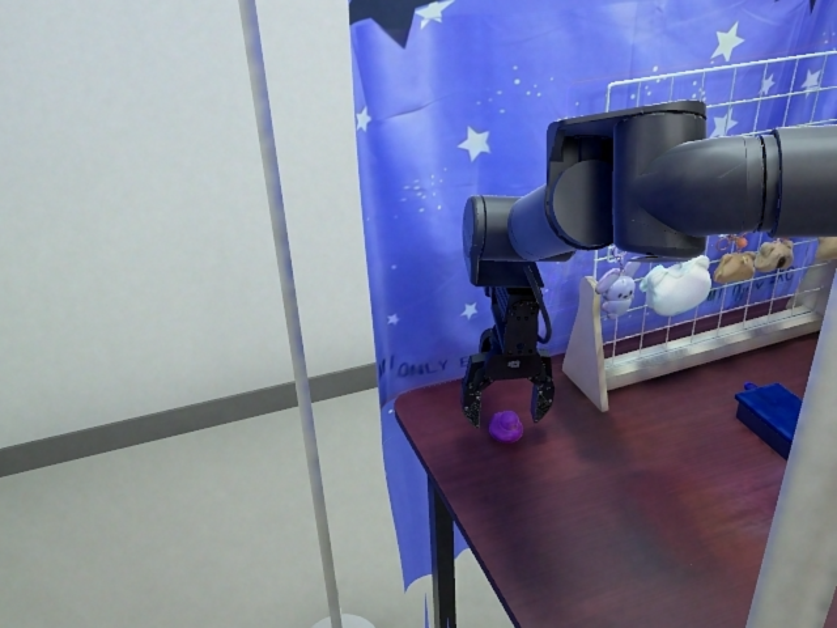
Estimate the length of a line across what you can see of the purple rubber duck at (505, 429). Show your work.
Actual span ≈ 4.9 cm
Endpoints: (498, 413), (512, 442)
Span in pixels = √((512 - 498)² + (442 - 413)²) = 32 px
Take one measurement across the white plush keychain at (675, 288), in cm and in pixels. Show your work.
Actual span ≈ 10.0 cm
Endpoints: (646, 295), (710, 280)
Span in pixels = √((710 - 646)² + (295 - 280)²) = 66 px
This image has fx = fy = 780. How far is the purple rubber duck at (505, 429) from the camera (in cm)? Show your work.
Depth = focal length · actual span / span in pixels = 780 · 4.9 / 32 = 119.4 cm
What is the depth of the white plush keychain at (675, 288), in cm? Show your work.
Depth = focal length · actual span / span in pixels = 780 · 10.0 / 66 = 118.2 cm
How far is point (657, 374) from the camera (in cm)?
123.9
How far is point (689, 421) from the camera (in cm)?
115.0
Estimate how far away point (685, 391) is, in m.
1.214
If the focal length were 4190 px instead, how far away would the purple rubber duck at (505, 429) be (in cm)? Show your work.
Depth = focal length · actual span / span in pixels = 4190 · 4.9 / 32 = 641.6 cm
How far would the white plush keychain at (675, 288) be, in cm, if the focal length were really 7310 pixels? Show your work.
Depth = focal length · actual span / span in pixels = 7310 · 10.0 / 66 = 1107.6 cm
